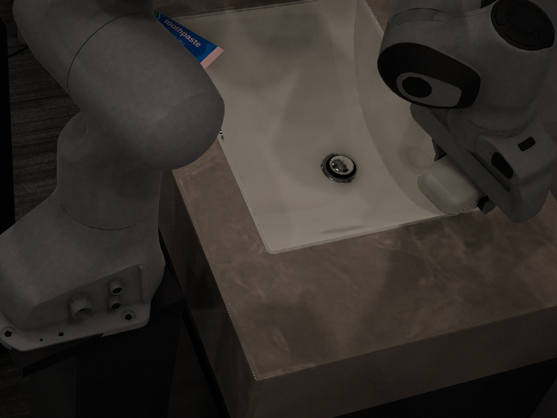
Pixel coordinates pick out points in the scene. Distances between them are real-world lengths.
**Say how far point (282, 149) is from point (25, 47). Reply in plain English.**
The real-world distance between point (282, 149) and point (25, 47) is approximately 4 feet.

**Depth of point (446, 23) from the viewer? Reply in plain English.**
The z-distance from the camera to point (446, 23) is 4 feet.

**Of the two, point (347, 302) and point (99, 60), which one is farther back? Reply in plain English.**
Between point (347, 302) and point (99, 60), the object deeper in the scene is point (347, 302).

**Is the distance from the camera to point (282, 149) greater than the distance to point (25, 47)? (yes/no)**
No.

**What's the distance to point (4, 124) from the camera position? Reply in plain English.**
Point (4, 124) sits 6 feet from the camera.

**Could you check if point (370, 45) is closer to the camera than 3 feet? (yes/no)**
No.

